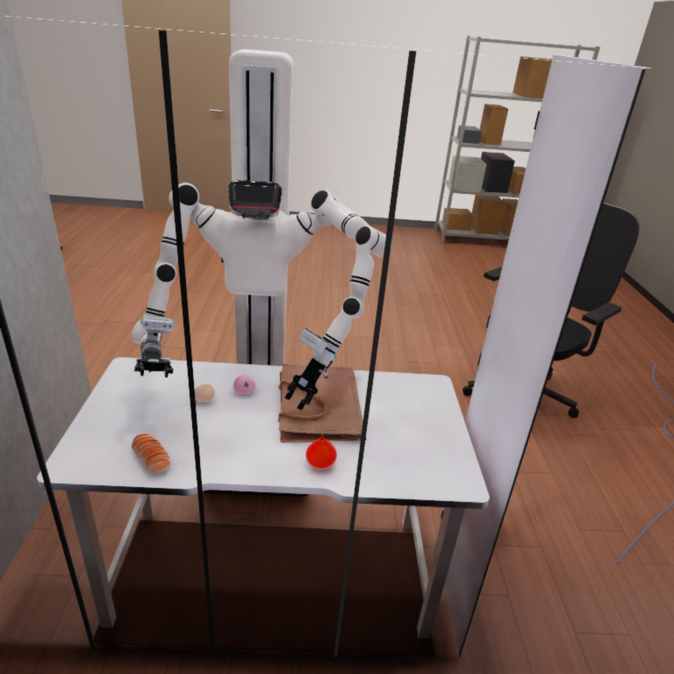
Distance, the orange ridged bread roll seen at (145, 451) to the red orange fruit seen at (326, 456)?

It comes to 0.49 m.

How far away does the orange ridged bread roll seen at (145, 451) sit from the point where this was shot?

Close to 1.46 m.

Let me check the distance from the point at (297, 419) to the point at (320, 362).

Around 0.21 m, point to point.

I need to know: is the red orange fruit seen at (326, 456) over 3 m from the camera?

no

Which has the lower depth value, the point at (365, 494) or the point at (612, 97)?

Closer: the point at (612, 97)

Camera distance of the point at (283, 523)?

The point at (283, 523) sits about 2.24 m away.

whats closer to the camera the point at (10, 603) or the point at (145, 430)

The closer one is the point at (145, 430).

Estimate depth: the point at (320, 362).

About 1.57 m from the camera.

